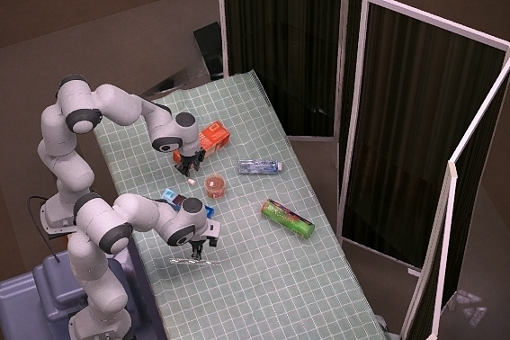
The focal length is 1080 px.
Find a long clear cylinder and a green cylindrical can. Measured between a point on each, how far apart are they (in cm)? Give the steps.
Long clear cylinder: pixel (174, 262), depth ≈ 400.0 cm
Green cylindrical can: pixel (289, 216), depth ≈ 403.1 cm
Gap in the image plane ≈ 46.1 cm
Depth gap = 403.1 - 400.0 = 3.1 cm
Total distance = √(gap in the image plane² + depth gap²) = √(46.1² + 3.1²) = 46.2 cm
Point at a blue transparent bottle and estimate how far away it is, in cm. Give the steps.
Pixel: (246, 166)
Edge pixels: (236, 166), (277, 166)
Size in pixels = 277 - 236 = 41 px
Real size ≈ 16.0 cm
Distance = focal length × real size / size in pixels = 1080 × 16.0 / 41 = 421.5 cm
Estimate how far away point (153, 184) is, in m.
4.21
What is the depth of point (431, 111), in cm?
365.5
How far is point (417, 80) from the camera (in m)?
3.56
